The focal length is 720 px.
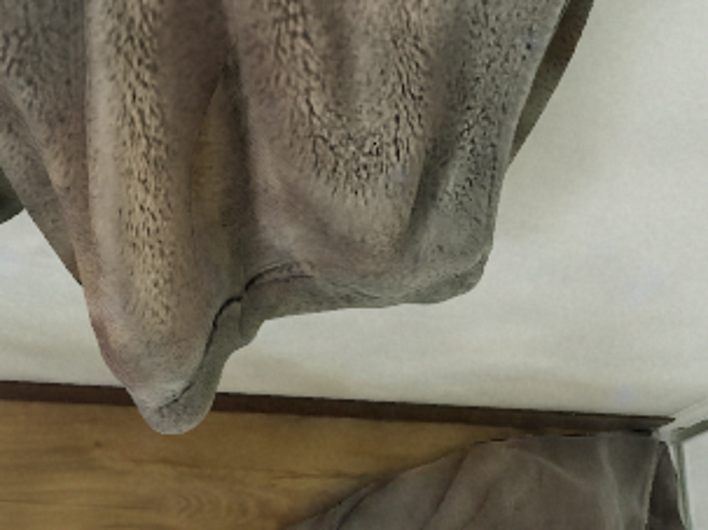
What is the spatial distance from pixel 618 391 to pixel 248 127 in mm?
888

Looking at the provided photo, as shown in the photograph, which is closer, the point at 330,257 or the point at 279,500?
the point at 330,257

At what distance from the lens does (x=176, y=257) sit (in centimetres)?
30.6

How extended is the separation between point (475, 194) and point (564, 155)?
7.06 inches

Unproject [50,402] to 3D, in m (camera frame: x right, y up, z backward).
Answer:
(-0.535, -0.245, -1.259)

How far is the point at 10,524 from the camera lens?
1.174 m

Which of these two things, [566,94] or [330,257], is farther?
[566,94]

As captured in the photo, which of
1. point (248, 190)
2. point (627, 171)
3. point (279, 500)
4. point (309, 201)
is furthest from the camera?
point (279, 500)

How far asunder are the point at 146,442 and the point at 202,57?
111.7 cm

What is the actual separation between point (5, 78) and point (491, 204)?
21.3 cm

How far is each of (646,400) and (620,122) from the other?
0.737 m

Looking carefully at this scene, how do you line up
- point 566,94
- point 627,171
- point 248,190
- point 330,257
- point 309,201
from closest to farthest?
point 309,201
point 248,190
point 330,257
point 566,94
point 627,171

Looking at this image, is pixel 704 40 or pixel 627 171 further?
pixel 627 171

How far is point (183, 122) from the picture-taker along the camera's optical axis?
0.246 metres

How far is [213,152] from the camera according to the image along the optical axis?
32.1 cm

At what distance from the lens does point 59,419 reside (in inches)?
49.12

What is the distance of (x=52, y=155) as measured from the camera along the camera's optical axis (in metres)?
0.266

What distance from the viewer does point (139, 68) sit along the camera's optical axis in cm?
21.8

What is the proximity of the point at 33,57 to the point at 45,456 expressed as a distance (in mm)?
1150

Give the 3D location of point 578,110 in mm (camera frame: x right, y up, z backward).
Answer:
(136, 92, -439)

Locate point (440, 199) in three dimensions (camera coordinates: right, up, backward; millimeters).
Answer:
(40, 29, -330)

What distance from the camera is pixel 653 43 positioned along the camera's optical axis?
0.384 metres

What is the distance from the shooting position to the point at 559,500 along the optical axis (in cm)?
114.5
